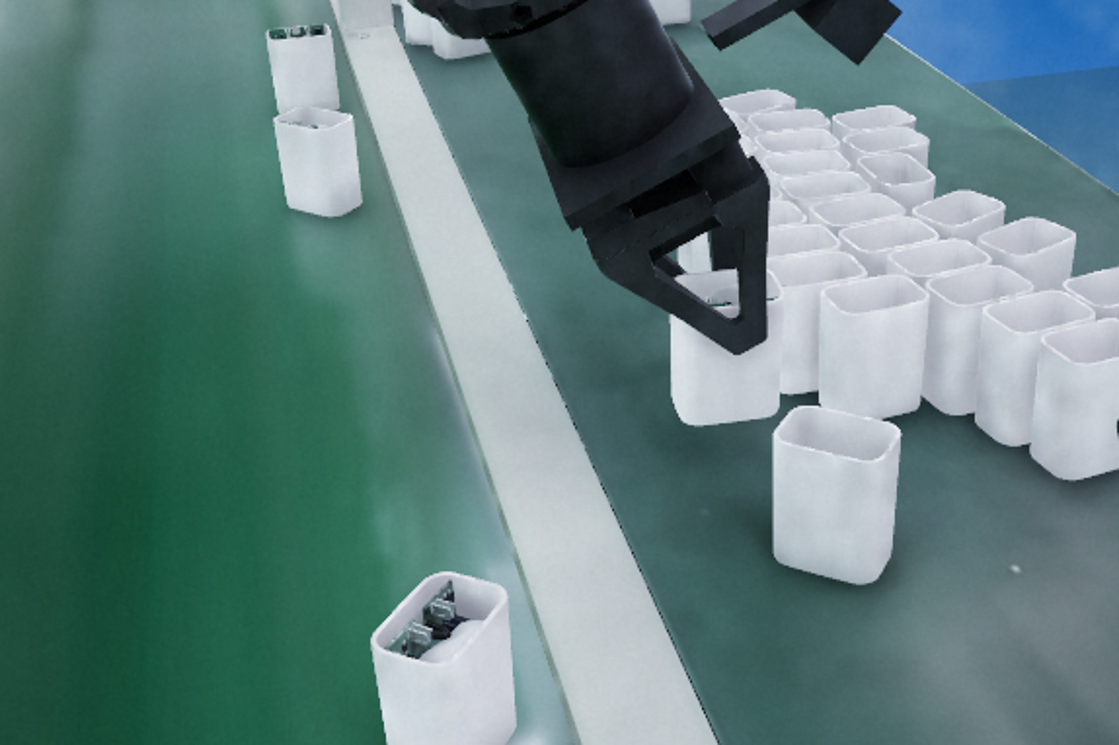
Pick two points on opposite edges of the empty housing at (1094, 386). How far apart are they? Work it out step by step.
Physical size: about 6.4 cm
Edge pixels: (1086, 477), (1101, 320)
Size in pixels = sqrt((1101 - 1086)^2 + (477 - 320)^2) = 158 px
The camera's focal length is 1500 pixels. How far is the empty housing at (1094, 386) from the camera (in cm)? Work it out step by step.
Distance = focal length * physical size / size in pixels = 1500 * 6.4 / 158 = 60.8 cm
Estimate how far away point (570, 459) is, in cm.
62.5
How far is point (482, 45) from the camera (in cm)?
111.8
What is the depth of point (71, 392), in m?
0.695
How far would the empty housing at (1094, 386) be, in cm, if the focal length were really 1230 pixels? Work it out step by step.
Distance = focal length * physical size / size in pixels = 1230 * 6.4 / 158 = 49.8 cm
